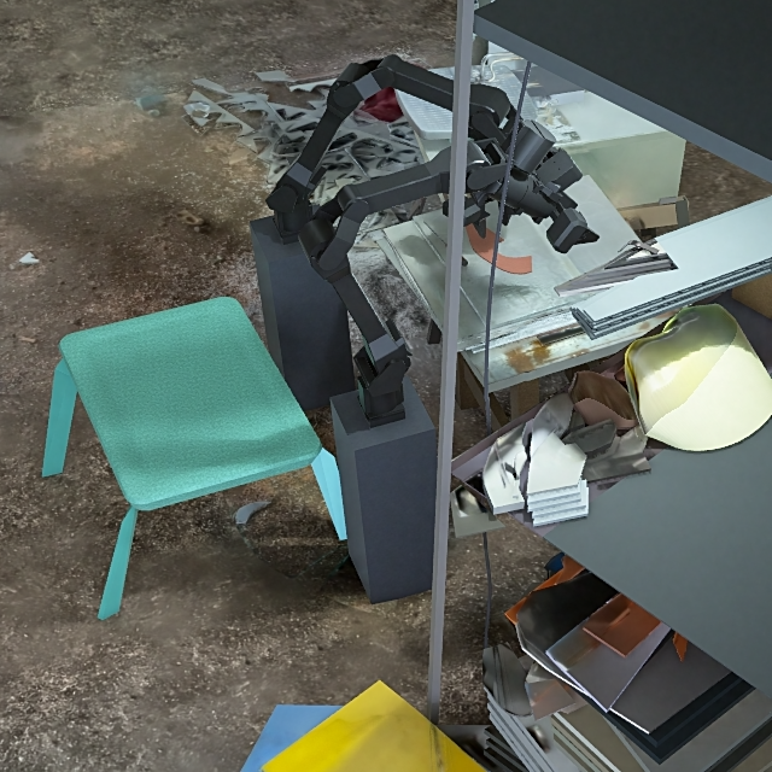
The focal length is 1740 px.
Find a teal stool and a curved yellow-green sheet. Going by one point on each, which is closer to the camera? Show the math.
Teal stool: pixel (173, 413), depth ≈ 304.1 cm
Curved yellow-green sheet: pixel (694, 381), depth ≈ 259.6 cm
Comparison: 259.6 < 304.1
Answer: curved yellow-green sheet
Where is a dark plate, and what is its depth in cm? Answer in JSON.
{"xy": [572, 606], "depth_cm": 261.9}
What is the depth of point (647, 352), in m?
2.621
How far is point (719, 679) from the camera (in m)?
2.536
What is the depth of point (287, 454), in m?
2.955
